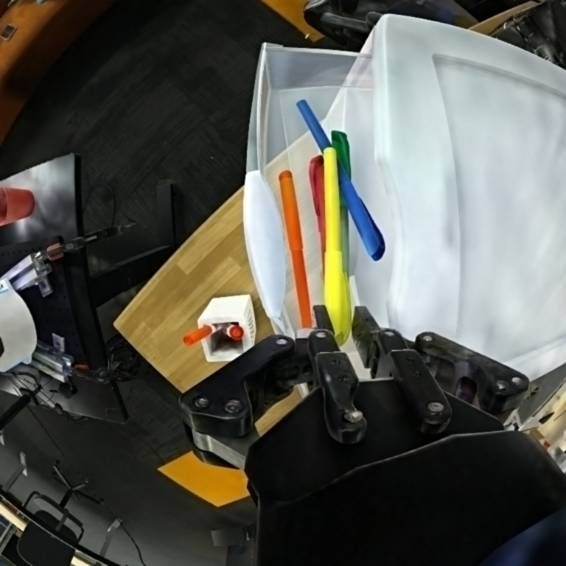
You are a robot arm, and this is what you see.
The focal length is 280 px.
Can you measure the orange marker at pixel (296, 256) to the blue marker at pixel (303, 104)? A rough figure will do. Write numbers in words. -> Twelve centimetres.
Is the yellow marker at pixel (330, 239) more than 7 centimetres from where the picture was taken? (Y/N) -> Y.
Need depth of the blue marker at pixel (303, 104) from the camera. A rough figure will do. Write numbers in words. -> Eighteen centimetres.
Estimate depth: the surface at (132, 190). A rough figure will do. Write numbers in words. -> One hundred eleven centimetres.
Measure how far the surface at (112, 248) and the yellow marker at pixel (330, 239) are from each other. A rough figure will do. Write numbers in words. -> One hundred thirty-four centimetres.
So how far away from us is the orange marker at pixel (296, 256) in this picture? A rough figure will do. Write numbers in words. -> Twenty-one centimetres.
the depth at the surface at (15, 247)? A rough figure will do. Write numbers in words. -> Forty centimetres.
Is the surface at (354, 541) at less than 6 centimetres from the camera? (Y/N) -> Y.
